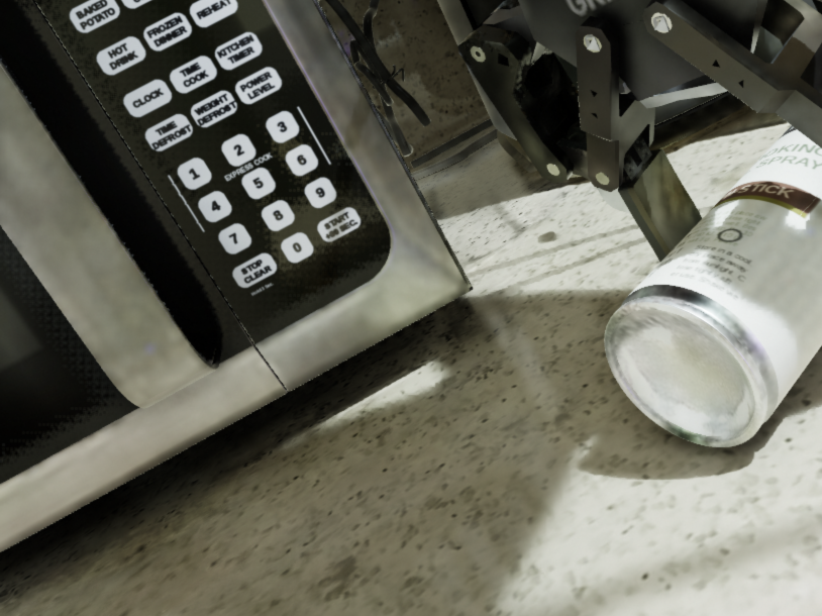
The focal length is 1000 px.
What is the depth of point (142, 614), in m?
0.360
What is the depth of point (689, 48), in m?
0.267
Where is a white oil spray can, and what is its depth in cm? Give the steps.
Position in the image: (724, 330)
Opposite edges: (684, 236), (814, 354)
Span in pixels = √((814 − 684)² + (354 − 236)²) = 176 px
True span ≈ 5.0 cm
Distance from the camera = focal length × true span ÷ span in pixels = 1000 × 5.0 ÷ 176 = 28.4 cm
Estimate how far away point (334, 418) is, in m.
0.436
